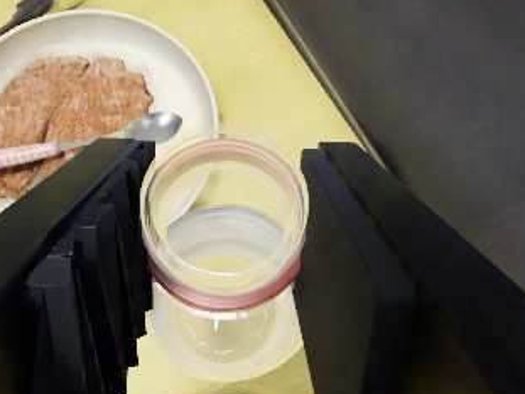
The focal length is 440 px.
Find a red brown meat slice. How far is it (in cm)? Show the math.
Location: (102, 114)
Edges: (50, 122), (143, 79)
Size in pixels = √((143 - 50)² + (122 - 79)²) = 102 px
True size ≈ 8.2 cm
Distance from the camera = focal length · true size / size in pixels = 440 · 8.2 / 102 = 35.4 cm
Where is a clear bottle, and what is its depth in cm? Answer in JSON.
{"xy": [233, 225], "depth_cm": 19.7}
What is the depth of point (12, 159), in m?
0.33
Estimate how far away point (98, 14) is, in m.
0.36
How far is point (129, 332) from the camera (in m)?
0.06
